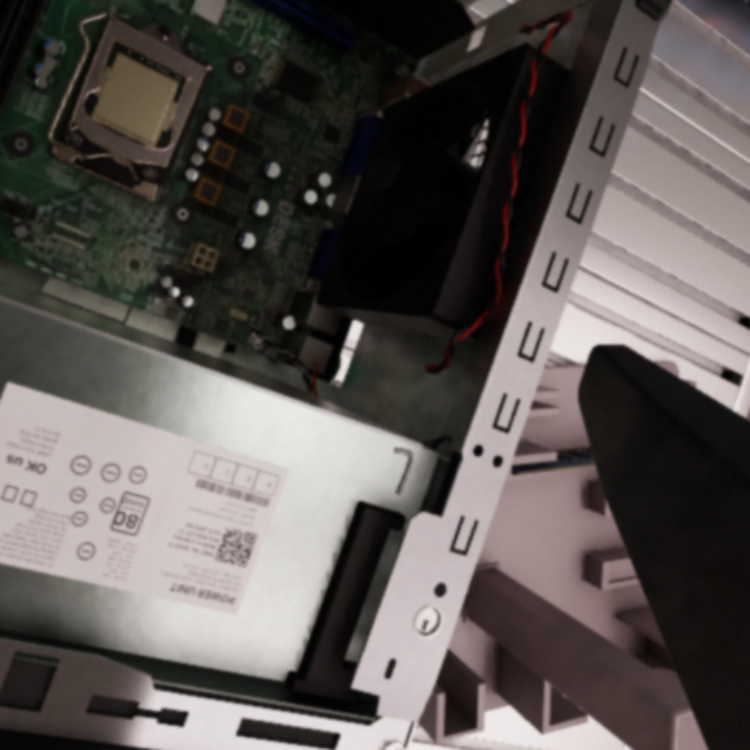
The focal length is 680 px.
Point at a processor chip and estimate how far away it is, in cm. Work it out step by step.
Position in the image: (138, 102)
Edge pixels: (122, 136), (153, 62)
Span in the image = √((153 - 122)² + (136 - 62)²) = 80 px
True span ≈ 3.7 cm
Depth = focal length × true span / span in the image = 680 × 3.7 / 80 = 31.4 cm
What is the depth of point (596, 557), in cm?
42.7
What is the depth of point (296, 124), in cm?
33.6
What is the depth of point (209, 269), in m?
0.315
